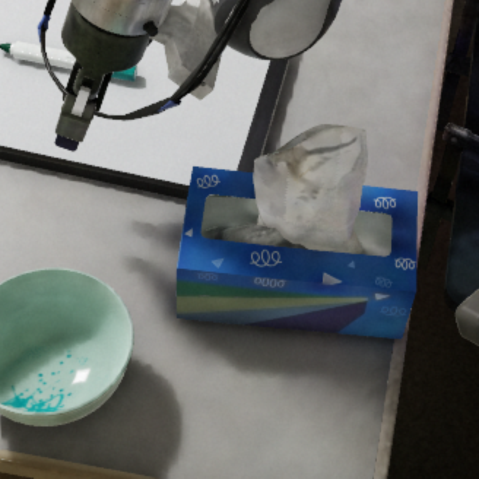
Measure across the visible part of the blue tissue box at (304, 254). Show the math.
Real size ≈ 22.4 cm
Opposite edges: (181, 241), (415, 267)
Apparent size = √((415 − 181)² + (267 − 241)²) = 235 px
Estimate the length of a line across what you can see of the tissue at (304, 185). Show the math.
Real size ≈ 10.3 cm
Opposite edges: (254, 181), (361, 190)
Apparent size = √((361 − 254)² + (190 − 181)²) = 107 px
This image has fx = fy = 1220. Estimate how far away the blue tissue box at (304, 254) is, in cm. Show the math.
Distance from the camera = focal length × real size ÷ apparent size = 1220 × 22.4 ÷ 235 = 116.3 cm
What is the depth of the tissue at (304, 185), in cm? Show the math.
Distance from the camera = focal length × real size ÷ apparent size = 1220 × 10.3 ÷ 107 = 117.4 cm
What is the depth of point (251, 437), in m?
1.140
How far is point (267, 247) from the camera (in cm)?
116.0
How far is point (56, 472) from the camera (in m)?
1.098
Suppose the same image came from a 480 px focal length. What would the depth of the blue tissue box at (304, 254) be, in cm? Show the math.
Distance from the camera = focal length × real size ÷ apparent size = 480 × 22.4 ÷ 235 = 45.8 cm
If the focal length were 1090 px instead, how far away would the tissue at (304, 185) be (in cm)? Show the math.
Distance from the camera = focal length × real size ÷ apparent size = 1090 × 10.3 ÷ 107 = 104.9 cm
